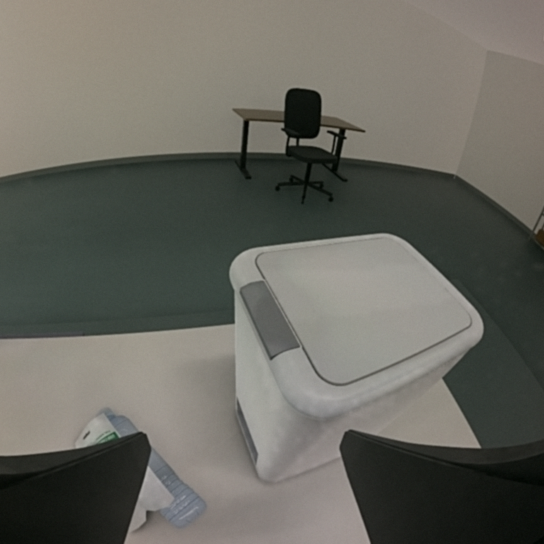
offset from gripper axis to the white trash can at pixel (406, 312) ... 150 mm to the right / 26 mm down
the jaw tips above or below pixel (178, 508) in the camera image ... above
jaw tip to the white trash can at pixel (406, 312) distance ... 208 mm
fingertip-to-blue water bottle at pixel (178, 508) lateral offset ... 87 mm to the left
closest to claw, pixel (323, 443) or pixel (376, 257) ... pixel (323, 443)
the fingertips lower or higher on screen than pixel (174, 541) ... higher
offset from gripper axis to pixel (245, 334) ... 4 mm to the right / 67 mm down
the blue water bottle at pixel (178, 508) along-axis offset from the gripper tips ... 107 mm
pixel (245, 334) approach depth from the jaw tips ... 178 mm
